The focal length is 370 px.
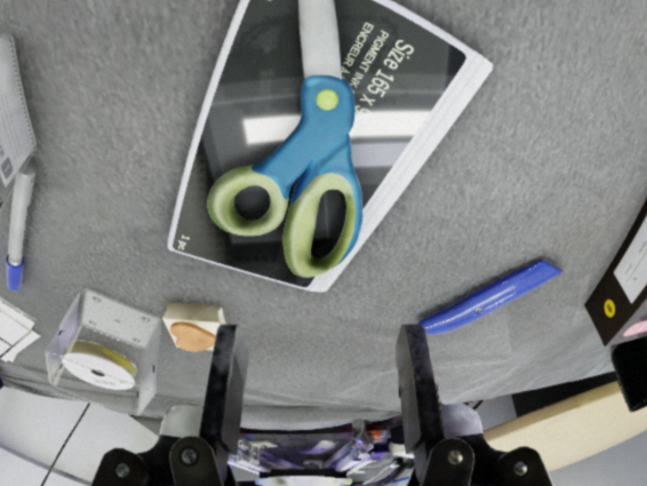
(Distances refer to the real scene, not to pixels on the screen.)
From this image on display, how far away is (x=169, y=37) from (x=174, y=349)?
31.6 centimetres

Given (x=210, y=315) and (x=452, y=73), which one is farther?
(x=210, y=315)

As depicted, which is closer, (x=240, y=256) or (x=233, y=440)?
(x=233, y=440)

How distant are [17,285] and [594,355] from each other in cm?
73.6

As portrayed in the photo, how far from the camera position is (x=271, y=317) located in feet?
1.05

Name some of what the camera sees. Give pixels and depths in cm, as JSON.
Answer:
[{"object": "blue utility knife", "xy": [504, 294], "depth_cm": 28.6}, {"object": "clear container", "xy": [126, 356], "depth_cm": 26.6}, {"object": "black mug", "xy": [630, 365], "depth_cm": 37.7}, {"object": "marker", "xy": [23, 191], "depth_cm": 19.4}, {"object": "cream block", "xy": [193, 323], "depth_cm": 29.4}]

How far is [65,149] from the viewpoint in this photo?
0.625 ft

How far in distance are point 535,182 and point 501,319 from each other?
0.17 m

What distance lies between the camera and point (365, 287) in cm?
29.4

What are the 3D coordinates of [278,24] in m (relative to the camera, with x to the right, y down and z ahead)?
(-0.019, -0.094, 0.139)

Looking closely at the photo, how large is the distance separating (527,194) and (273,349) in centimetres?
27.3

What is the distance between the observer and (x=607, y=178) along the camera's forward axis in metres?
0.21

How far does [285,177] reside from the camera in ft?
0.59

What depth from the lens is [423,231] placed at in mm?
252

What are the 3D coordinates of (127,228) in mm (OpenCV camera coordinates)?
(-141, -11, 239)

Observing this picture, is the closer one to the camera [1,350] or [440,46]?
[440,46]

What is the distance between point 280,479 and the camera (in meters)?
0.56

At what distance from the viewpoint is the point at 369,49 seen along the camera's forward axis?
14.8cm
